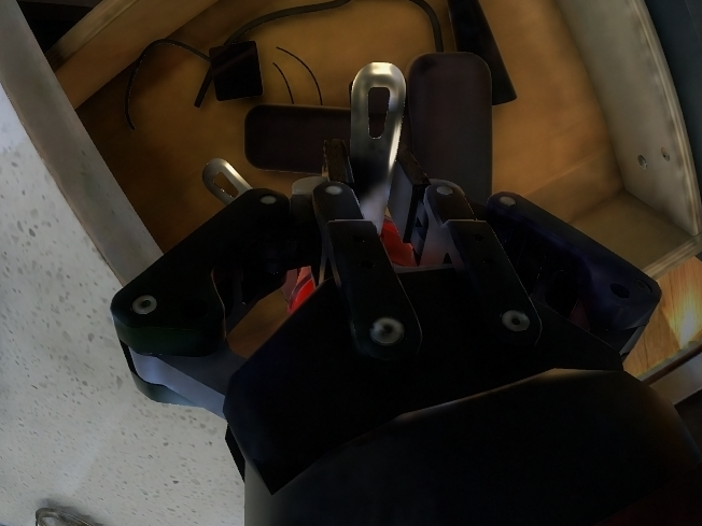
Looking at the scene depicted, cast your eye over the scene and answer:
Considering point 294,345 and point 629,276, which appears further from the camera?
point 629,276

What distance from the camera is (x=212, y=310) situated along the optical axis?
8.4 centimetres

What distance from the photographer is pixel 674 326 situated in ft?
4.06

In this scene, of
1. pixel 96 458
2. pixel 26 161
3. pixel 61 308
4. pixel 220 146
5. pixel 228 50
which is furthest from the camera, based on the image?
pixel 220 146

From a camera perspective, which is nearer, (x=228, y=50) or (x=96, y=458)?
(x=96, y=458)

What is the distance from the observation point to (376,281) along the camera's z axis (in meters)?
0.09

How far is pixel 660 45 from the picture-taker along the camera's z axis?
0.550 feet

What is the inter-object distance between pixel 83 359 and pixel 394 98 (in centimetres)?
16.7

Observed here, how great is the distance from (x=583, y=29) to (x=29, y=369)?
1.164 feet

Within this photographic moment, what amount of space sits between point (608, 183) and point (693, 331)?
55.68 inches

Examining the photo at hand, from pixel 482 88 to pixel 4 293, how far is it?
0.832 feet

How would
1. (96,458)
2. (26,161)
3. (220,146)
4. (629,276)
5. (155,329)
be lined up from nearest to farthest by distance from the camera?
1. (155,329)
2. (629,276)
3. (26,161)
4. (96,458)
5. (220,146)

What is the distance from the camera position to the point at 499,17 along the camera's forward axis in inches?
9.50

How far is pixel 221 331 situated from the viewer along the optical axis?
3.32 inches

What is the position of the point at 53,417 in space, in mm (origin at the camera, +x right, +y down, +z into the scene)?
(-152, 88, 196)

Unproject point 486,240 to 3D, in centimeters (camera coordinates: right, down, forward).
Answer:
(3.2, -0.5, 10.4)

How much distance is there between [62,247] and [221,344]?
0.11 meters

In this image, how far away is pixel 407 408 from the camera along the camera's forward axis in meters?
0.07

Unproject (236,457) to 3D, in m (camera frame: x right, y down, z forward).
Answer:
(-0.020, 0.037, 0.078)

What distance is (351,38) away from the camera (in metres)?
0.25

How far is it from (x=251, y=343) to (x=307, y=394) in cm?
29.0

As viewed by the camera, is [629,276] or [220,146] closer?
[629,276]

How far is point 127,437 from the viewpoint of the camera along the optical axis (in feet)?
0.64
